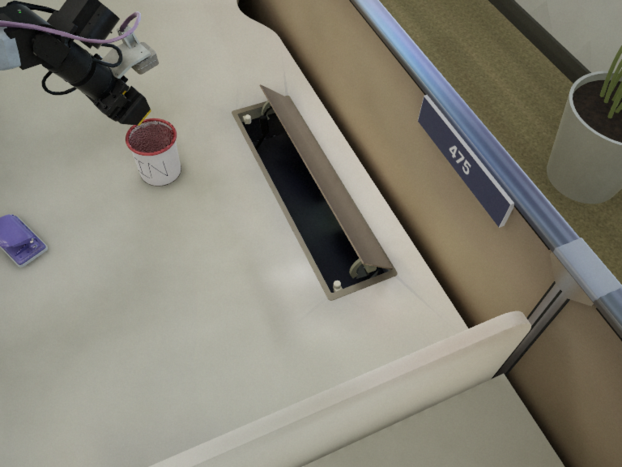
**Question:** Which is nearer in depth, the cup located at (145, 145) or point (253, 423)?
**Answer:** Point (253, 423)

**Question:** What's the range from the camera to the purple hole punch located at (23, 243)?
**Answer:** 99.1 centimetres

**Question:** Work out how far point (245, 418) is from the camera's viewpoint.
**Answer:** 86.5 centimetres

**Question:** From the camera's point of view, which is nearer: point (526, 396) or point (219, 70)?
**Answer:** Point (526, 396)

